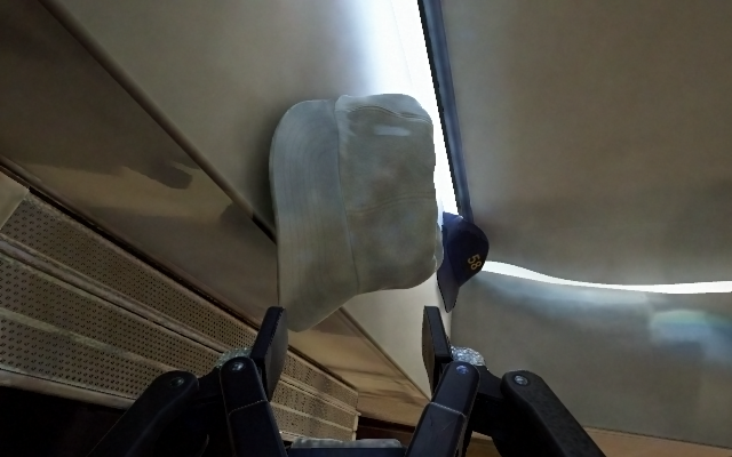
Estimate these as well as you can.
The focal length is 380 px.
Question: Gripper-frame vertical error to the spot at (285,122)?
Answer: 83 millimetres up.

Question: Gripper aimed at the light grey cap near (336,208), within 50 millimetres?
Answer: Yep.

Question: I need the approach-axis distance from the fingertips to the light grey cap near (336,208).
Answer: 96 millimetres.

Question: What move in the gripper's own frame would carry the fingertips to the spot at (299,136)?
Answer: 37 millimetres to the left, then 74 millimetres up, then 91 millimetres forward.

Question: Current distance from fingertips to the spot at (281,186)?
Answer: 85 millimetres.

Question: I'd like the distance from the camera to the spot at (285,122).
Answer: 232 millimetres.

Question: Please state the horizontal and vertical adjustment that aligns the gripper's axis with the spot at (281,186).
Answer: 42 millimetres to the left, then 51 millimetres up.

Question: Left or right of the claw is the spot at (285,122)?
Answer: Left.

